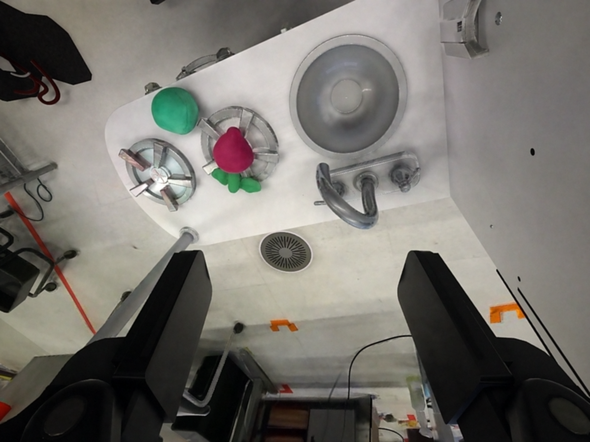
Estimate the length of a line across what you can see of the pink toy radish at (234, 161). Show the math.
Actual size: about 5.7 cm
Edges: (217, 165), (253, 157)
Apparent size = sqrt((253 - 217)^2 + (165 - 157)^2) = 37 px
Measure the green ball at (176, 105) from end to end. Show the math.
Actual size: about 6.5 cm
Edges: (168, 131), (182, 88)
Apparent size = sqrt((182 - 168)^2 + (131 - 88)^2) = 45 px
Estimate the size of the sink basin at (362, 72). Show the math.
Actual size: about 16.3 cm
Edges: (296, 70), (400, 122)
Apparent size = sqrt((400 - 296)^2 + (122 - 70)^2) = 116 px
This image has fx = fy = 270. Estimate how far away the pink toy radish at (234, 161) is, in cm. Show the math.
Depth = focal length * actual size / apparent size = 270 * 5.7 / 37 = 41.6 cm
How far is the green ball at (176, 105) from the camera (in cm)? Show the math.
Depth = focal length * actual size / apparent size = 270 * 6.5 / 45 = 39.0 cm
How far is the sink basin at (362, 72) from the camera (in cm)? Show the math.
Depth = focal length * actual size / apparent size = 270 * 16.3 / 116 = 37.9 cm
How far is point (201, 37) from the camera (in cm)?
74.8
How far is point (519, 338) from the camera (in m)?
1.192
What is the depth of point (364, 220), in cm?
30.2
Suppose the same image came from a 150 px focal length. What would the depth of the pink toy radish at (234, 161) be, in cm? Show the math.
Depth = focal length * actual size / apparent size = 150 * 5.7 / 37 = 23.1 cm
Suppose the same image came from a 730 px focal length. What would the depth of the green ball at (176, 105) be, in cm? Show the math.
Depth = focal length * actual size / apparent size = 730 * 6.5 / 45 = 105.4 cm
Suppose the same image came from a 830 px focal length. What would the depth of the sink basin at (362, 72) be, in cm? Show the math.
Depth = focal length * actual size / apparent size = 830 * 16.3 / 116 = 116.6 cm
